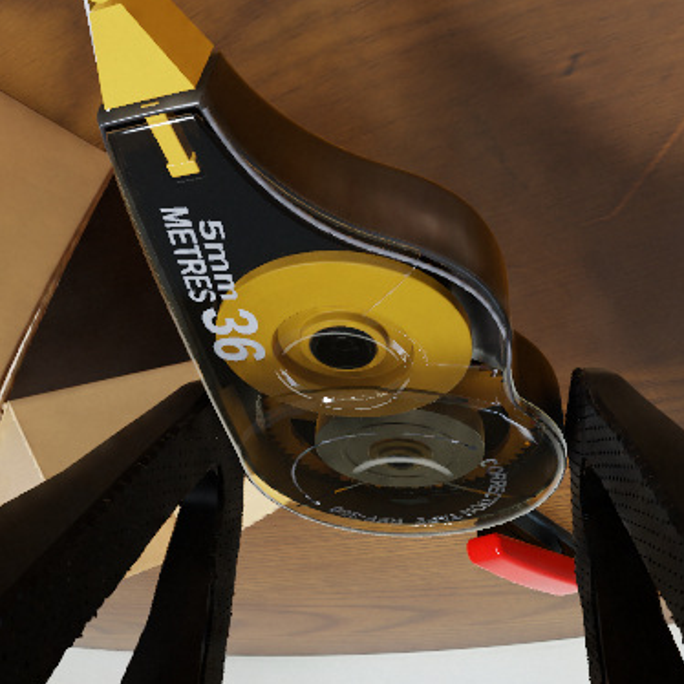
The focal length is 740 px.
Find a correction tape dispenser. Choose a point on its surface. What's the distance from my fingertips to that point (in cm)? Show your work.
Where the fingertips would meet: pixel (403, 398), depth: about 10.7 cm
Correction tape dispenser: pixel (328, 364), depth: about 8.1 cm
Forward = object depth - fingertip depth = 8.1 - 10.7 = -2.6 cm
Right of the fingertips: about -0.7 cm
Down from the fingertips: about -0.7 cm
Distance = sqrt(forward^2 + right^2 + down^2) = sqrt((-2.6)^2 + (-0.7)^2 + (-0.7)^2) = 2.8 cm
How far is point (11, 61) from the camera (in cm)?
19.2
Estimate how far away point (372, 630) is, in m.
0.576
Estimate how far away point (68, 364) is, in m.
0.312
